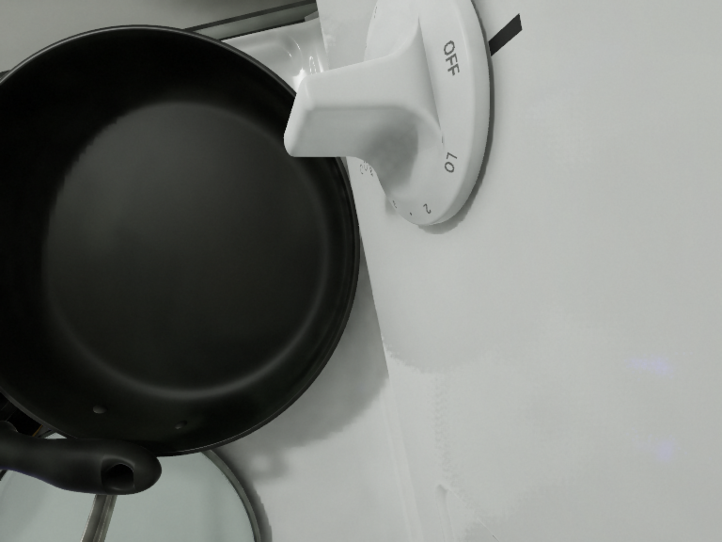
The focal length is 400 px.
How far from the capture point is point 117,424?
0.906 feet

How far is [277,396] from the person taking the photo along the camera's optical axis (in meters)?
0.269

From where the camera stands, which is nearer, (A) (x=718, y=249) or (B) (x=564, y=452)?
(A) (x=718, y=249)

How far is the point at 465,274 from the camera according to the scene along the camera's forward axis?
9.4cm

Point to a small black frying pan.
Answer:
(114, 477)

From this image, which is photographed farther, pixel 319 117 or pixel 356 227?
pixel 356 227

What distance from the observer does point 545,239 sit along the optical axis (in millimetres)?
67

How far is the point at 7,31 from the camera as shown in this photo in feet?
0.987

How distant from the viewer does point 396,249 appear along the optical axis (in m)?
0.132

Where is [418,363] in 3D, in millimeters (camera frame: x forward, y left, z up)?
(135, -20, -32)

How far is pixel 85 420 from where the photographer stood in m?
0.271

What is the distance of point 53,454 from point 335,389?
0.185 meters

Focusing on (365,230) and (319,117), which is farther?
(365,230)

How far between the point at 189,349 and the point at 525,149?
0.295 meters

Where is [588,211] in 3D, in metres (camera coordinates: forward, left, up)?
(0.058, -0.033, 0.009)

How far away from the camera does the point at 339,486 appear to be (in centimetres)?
32.5

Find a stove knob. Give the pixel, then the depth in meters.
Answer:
(405, 116), 0.078 meters

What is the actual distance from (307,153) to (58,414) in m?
0.281
